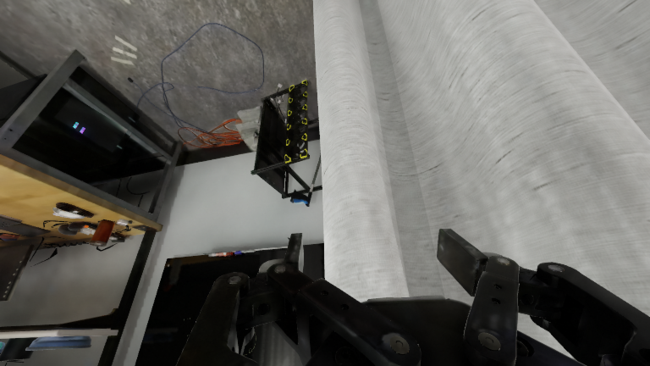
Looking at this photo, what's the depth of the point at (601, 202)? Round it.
16 cm

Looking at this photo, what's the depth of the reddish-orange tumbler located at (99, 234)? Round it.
151 cm

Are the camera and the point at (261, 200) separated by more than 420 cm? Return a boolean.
False

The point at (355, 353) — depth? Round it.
7 cm

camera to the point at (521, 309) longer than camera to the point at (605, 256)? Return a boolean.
False

